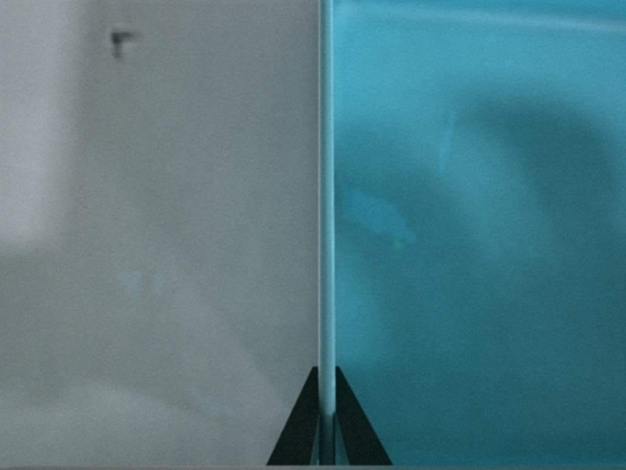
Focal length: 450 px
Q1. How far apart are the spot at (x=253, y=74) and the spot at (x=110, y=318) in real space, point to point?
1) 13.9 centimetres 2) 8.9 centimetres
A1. 1

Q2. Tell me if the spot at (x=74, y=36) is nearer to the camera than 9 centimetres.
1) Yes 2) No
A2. 2

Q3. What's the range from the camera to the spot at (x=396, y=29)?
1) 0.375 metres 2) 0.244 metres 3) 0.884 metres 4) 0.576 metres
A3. 2

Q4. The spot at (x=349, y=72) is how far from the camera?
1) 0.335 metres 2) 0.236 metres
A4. 2

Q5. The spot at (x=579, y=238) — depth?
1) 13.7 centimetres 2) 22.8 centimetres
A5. 2

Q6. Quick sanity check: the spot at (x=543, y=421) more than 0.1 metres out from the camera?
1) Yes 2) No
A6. 1

